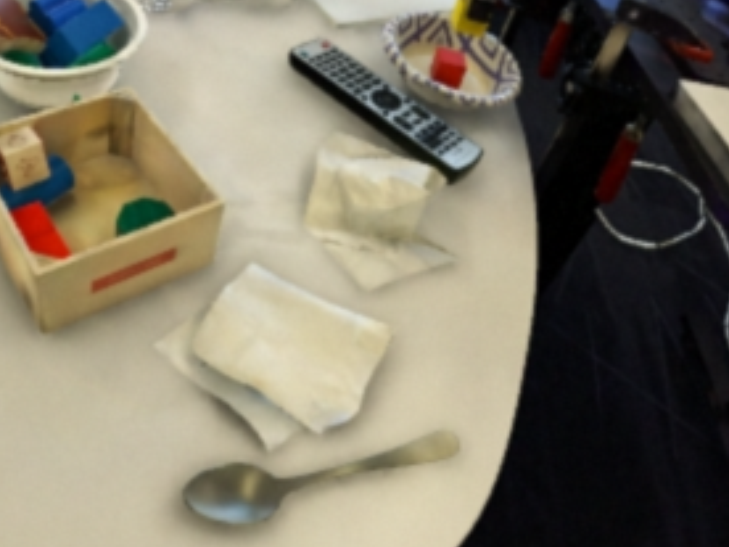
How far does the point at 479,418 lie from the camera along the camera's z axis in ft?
1.532

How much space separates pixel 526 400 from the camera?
1436 mm

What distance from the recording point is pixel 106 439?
1.255 ft

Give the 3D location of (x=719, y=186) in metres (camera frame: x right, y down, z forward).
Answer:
(0.250, -0.050, 0.453)

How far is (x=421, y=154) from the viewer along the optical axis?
23.57 inches

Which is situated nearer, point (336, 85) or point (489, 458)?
point (489, 458)

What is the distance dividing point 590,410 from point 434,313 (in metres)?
1.079

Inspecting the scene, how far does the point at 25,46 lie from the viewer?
0.502 meters

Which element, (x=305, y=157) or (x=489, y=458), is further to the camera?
(x=305, y=157)

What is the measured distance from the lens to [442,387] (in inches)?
18.70

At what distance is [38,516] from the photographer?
34.1 cm

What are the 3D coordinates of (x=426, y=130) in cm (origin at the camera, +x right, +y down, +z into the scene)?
(5.6, -12.3, 61.0)

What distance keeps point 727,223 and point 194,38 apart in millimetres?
504

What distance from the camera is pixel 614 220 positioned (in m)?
1.893

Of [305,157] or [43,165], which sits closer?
[43,165]

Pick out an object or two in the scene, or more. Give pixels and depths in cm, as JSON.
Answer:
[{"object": "paper towel", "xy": [299, 358], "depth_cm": 43.9}]

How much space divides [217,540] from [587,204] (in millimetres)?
581

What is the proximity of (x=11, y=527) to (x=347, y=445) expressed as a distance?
201mm
